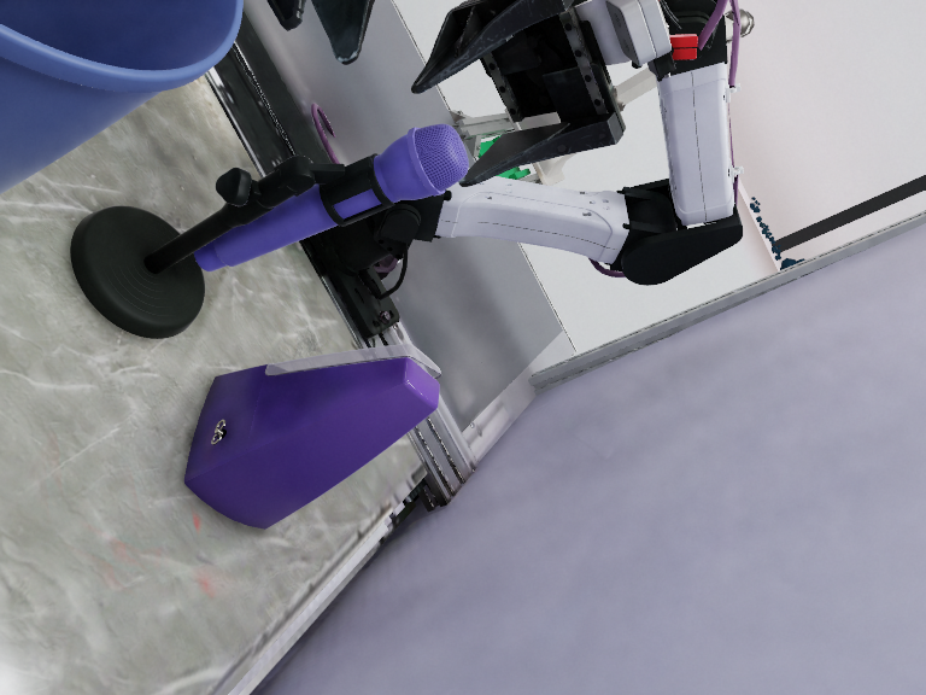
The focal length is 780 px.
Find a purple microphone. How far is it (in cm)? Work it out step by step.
Position in the image: (404, 174)
Endpoints: (375, 171), (466, 153)
Span in pixels = √((466 − 375)² + (171 − 153)²) = 93 px
True span ≈ 6.6 cm
Distance from the camera = focal length × true span / span in pixels = 780 × 6.6 / 93 = 55.4 cm
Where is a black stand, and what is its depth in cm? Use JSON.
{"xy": [130, 263], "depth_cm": 60.5}
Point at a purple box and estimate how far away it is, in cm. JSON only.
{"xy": [294, 453], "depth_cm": 56.3}
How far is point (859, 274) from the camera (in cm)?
83.3
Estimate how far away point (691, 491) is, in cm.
55.6
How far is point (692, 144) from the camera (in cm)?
71.8
